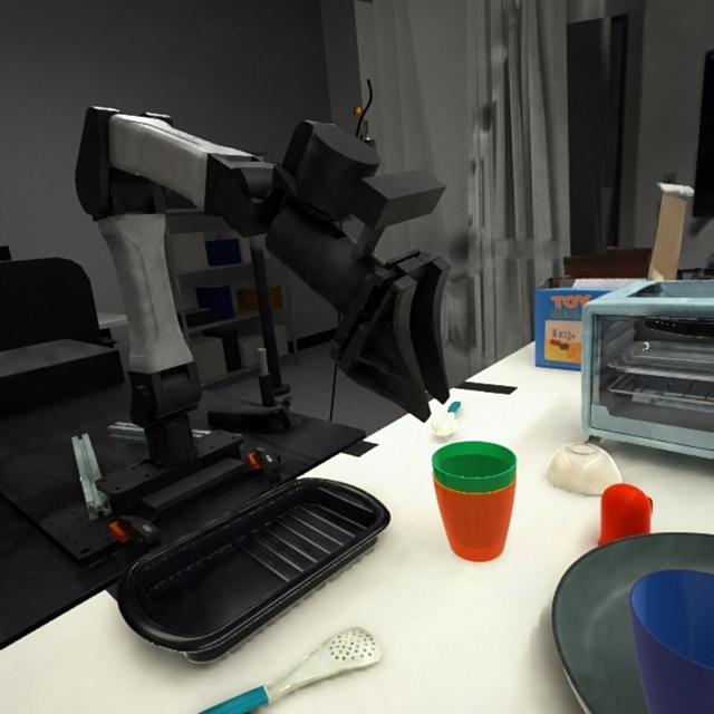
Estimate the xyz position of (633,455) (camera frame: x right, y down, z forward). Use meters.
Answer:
(0.351, 0.125, 0.628)

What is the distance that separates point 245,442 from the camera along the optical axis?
0.827 meters

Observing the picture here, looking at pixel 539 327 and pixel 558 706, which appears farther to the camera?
pixel 539 327

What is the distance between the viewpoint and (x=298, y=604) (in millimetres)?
429

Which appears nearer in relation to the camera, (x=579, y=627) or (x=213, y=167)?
(x=579, y=627)

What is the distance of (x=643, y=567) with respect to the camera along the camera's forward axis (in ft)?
1.347

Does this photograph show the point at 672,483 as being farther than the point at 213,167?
Yes

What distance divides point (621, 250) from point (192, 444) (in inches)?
36.59

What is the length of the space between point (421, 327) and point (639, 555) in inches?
10.39

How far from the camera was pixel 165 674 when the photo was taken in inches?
14.61

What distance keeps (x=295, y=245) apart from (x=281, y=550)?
1.000 ft

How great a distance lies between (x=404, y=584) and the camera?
441 millimetres

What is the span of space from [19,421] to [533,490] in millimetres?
1062

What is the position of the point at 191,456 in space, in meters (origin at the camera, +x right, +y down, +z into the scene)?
(-0.232, 0.140, 0.693)

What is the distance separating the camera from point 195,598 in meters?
0.445

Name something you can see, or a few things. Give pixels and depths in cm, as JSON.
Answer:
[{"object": "cream bowl", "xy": [565, 470], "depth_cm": 56.6}, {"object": "green cup", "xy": [465, 463], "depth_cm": 49.8}, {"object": "black tray", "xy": [157, 599], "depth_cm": 44.9}, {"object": "slotted utensil", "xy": [298, 676], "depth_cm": 35.3}, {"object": "orange cup", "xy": [485, 517], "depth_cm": 43.3}]

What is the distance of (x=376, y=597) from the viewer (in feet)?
1.404

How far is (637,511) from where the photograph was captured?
43.2cm
